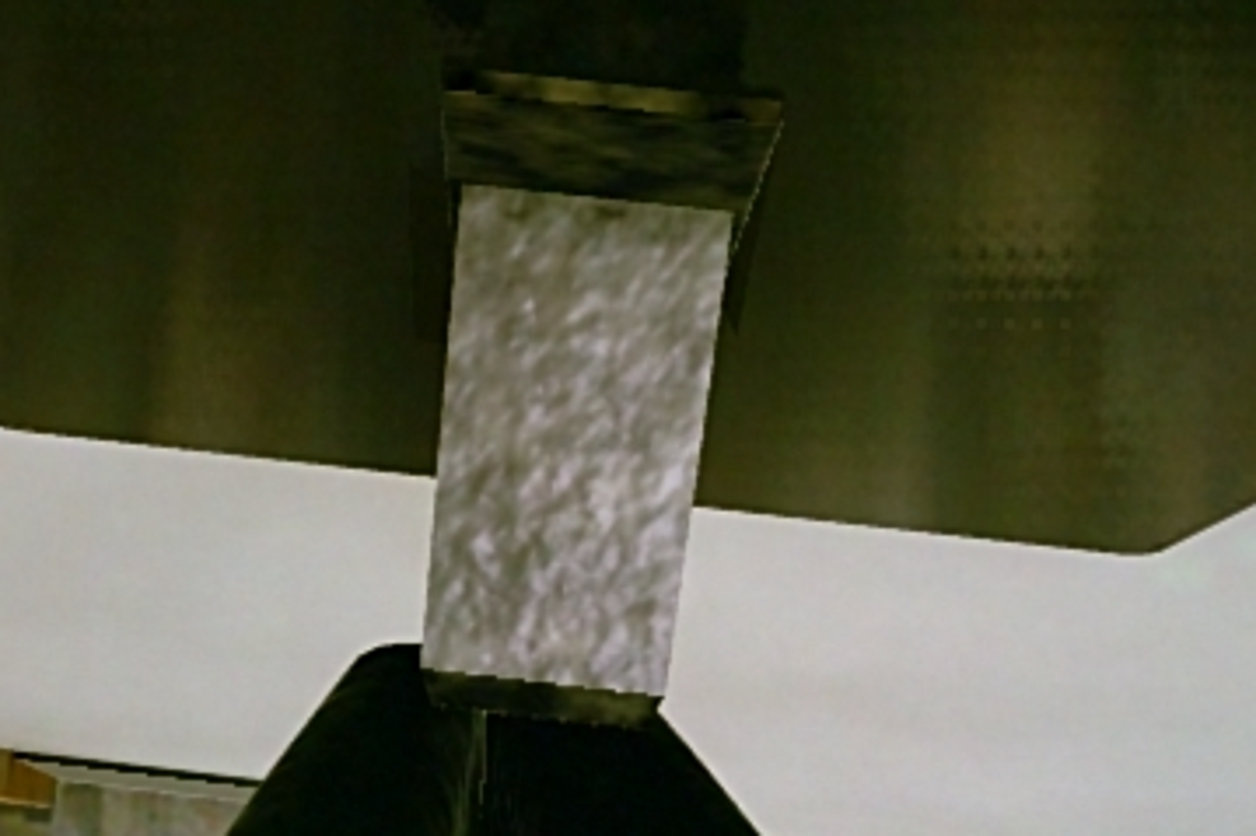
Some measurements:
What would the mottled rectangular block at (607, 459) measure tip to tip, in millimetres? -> 16
